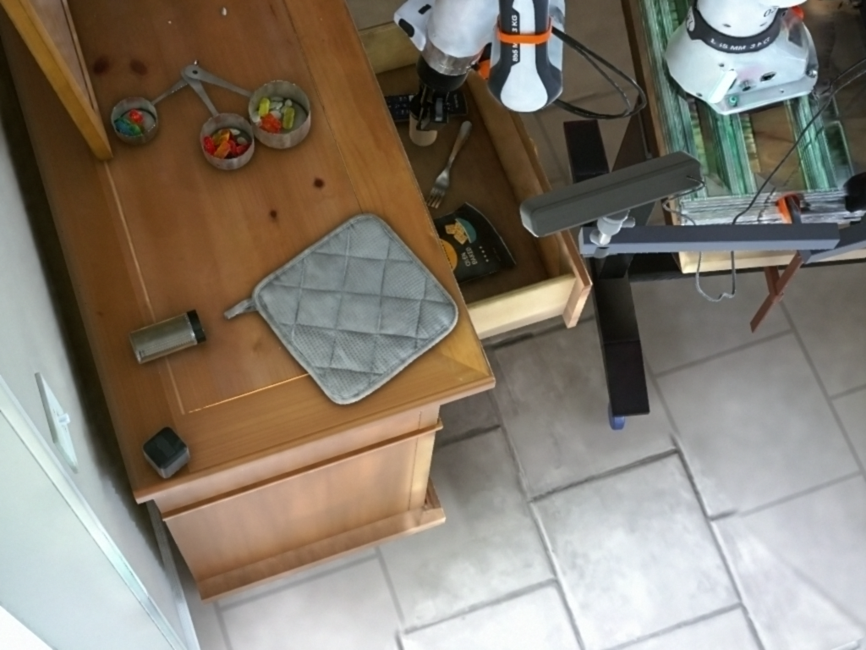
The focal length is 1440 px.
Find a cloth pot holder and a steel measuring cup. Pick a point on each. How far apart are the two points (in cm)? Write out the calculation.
Cloth pot holder: pixel (382, 322), depth ≈ 188.0 cm
Steel measuring cup: pixel (219, 124), depth ≈ 198.0 cm
Gap across the image ≈ 35.4 cm
Depth gap = 198.0 − 188.0 = 10.0 cm
Total distance = √(gap across the image² + depth gap²) = √(35.4² + 10.0²) = 36.8 cm
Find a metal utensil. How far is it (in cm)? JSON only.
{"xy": [463, 135], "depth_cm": 229.1}
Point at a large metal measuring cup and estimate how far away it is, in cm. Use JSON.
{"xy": [291, 135], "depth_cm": 195.2}
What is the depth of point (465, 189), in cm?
225.7
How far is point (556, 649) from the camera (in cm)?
260.7
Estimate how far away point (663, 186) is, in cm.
135.3
